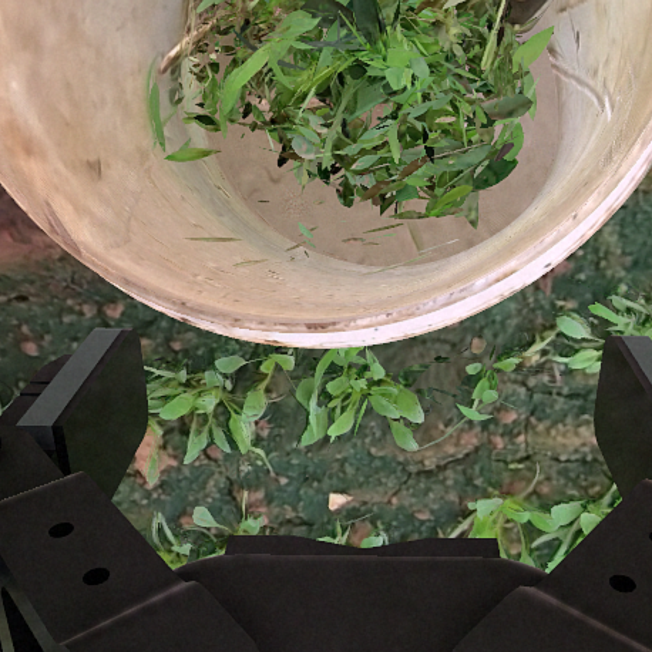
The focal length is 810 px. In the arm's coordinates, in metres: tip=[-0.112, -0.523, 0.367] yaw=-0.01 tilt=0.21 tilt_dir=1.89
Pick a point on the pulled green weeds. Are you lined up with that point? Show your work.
Pulled green weeds: at (450, 151)
Spot straight below the gripper: (420, 213)
Gap right in the picture: about 0.018 m
Gap up in the picture: about 0.038 m
Picture right, in the arm's axes = (cos(yaw), sin(yaw)) = (cos(-0.01), sin(-0.01)) = (1.000, -0.010)
Picture up, in the arm's axes = (-sin(yaw), cos(yaw)) = (0.010, 1.000)
Move = gap right * picture right + gap up * picture up = 0.018 * (1.000, -0.010) + 0.038 * (0.010, 1.000) = (0.018, 0.038) m
New position = tip + move = (-0.112, -0.523) + (0.018, 0.038) = (-0.094, -0.485) m
Distance to move = sqrt(0.018^2 + 0.038^2) = 0.042 m
Lined up (within 0.02 m)? 0.042 >= 0.02, so no
